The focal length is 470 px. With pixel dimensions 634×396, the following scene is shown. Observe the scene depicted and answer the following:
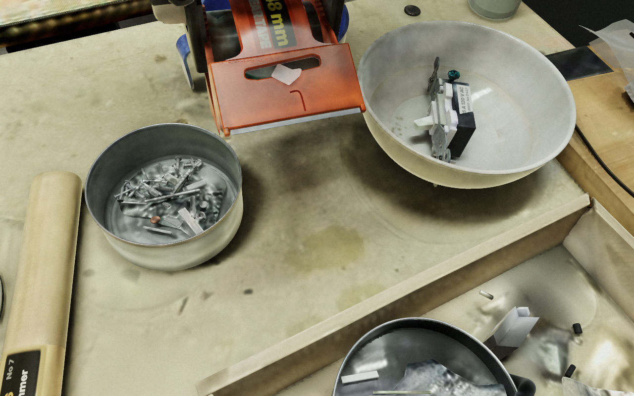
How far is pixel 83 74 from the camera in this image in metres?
0.354

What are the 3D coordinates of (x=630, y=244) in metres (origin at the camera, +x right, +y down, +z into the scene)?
(0.172, 0.025, 0.257)

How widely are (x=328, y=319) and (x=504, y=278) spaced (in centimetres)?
12.5

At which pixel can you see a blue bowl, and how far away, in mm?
[183, 45], 321 mm

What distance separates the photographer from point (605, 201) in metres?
0.314

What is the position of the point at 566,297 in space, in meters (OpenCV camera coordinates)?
(0.148, 0.059, 0.278)

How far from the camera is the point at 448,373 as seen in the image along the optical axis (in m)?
0.213

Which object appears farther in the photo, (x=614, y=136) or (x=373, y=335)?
(x=614, y=136)

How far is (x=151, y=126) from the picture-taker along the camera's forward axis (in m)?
0.287

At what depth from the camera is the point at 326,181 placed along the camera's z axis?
1.036 ft

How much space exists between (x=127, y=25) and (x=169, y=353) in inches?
71.07

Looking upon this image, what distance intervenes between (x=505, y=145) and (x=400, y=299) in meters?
0.167

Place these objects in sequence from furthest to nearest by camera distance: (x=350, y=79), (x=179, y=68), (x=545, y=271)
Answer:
(x=179, y=68) > (x=545, y=271) > (x=350, y=79)

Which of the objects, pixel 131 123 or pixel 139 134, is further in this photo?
pixel 131 123

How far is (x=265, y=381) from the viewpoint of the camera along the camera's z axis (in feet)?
0.715

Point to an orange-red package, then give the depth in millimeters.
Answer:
[292,41], 192 millimeters

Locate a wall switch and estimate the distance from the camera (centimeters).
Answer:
(452, 103), 32.3 centimeters

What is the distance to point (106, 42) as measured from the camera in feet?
1.234

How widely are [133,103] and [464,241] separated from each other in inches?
9.88

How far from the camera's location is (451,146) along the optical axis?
32.2 cm
